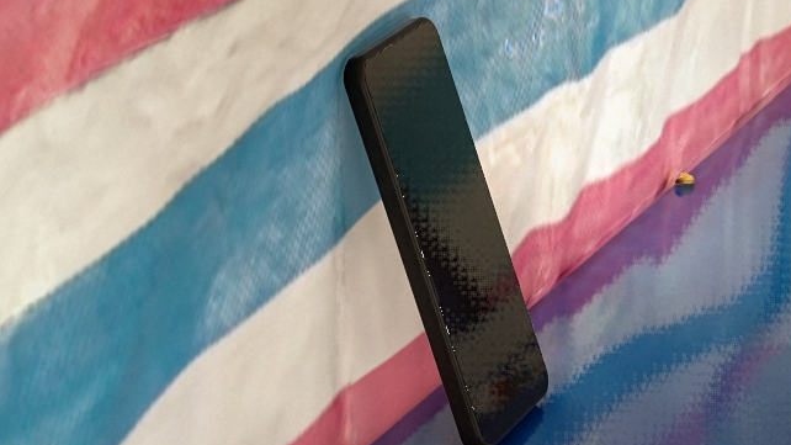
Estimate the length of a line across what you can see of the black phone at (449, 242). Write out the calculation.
Actual span ~ 16.6 cm
Endpoints: (383, 35), (510, 429)
Span in the image = sqrt((510 - 383)**2 + (429 - 35)**2) = 414 px
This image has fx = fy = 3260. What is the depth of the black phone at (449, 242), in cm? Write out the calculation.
Distance from the camera = focal length * actual span / span in the image = 3260 * 16.6 / 414 = 130.7 cm
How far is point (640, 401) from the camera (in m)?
1.358
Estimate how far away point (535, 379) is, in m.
1.336
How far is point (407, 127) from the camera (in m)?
1.275
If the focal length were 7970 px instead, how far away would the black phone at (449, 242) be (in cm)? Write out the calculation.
Distance from the camera = focal length * actual span / span in the image = 7970 * 16.6 / 414 = 319.6 cm
